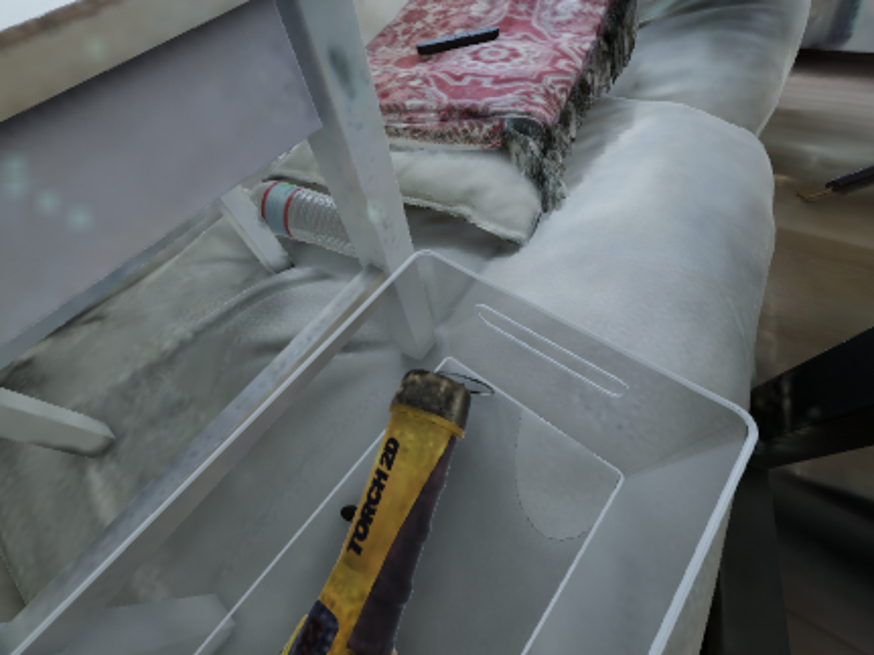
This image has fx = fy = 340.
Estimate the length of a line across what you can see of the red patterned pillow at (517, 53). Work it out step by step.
True size ≈ 34.7 cm
Endpoints: (404, 4), (607, 93)
Size in pixels = √((607 − 404)² + (93 − 4)²) = 222 px
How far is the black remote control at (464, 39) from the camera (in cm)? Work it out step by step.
True size ≈ 11.0 cm
Endpoints: (415, 50), (498, 32)
Size in pixels = √((498 − 415)² + (50 − 32)²) = 85 px
Distance from the camera = focal length × true size ÷ size in pixels = 340 × 11.0 ÷ 85 = 44.0 cm
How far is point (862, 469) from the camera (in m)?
0.568
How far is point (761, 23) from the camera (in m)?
0.587
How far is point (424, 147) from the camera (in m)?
0.396
